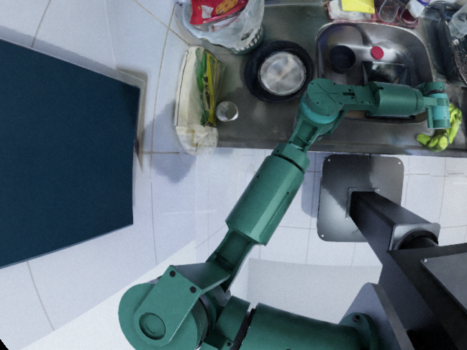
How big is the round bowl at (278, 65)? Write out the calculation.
Physical span ≈ 12.6 cm
Edges: (260, 73), (304, 73)
Span in pixels = 304 − 260 = 44 px
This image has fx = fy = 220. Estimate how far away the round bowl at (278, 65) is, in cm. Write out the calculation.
Depth = focal length × physical span / span in pixels = 220 × 12.6 / 44 = 63.0 cm
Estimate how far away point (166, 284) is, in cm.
13.4
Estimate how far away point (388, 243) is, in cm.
48.0
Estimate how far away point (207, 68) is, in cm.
61.4
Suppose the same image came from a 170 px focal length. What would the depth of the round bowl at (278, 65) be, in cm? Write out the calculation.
Depth = focal length × physical span / span in pixels = 170 × 12.6 / 44 = 48.7 cm
